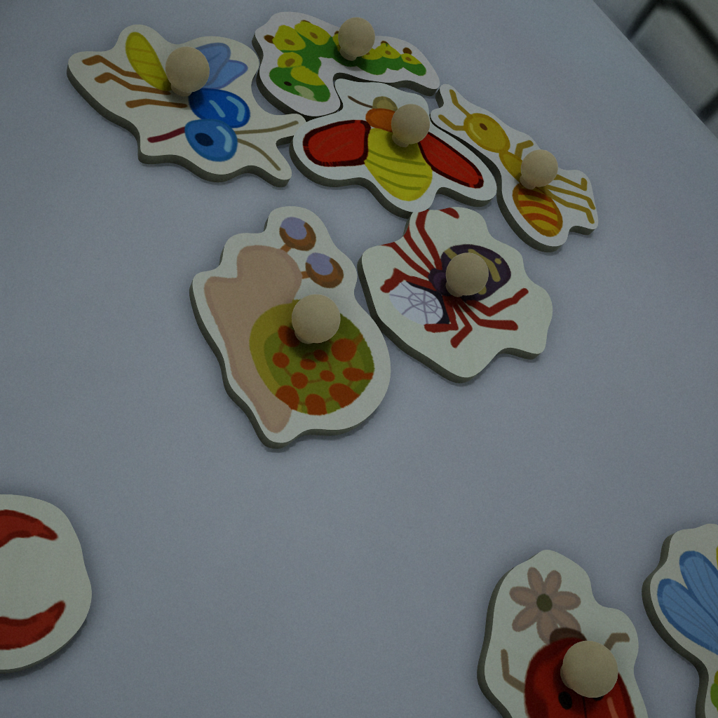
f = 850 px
Operator: Estimate how far from the lens the spot at <300, 267> is. In mm, please.
Robot: 232mm.
Operator: Is the spot at <235, 135> more distant from the camera than 400mm? Reply YES or NO.
Robot: NO.
Operator: I'd like to know the distance between the spot at <300, 267> and the spot at <322, 50>. In mm, please.
Robot: 94mm.
Operator: am i right that the spot at <261, 426> is further from camera than the spot at <422, 335>
Reply YES or NO.
Robot: NO.
Operator: When you look at this photo, can you tell me which of the two, the spot at <322, 50> or the spot at <387, 368>, is positioned farther away from the camera that took it?
Robot: The spot at <322, 50>.
Operator: please estimate depth for the spot at <385, 192>
In mm, please.
Robot: 262mm.
Operator: Kindly provide the distance between the spot at <235, 135> and the spot at <387, 368>. In mm, please.
Robot: 83mm.
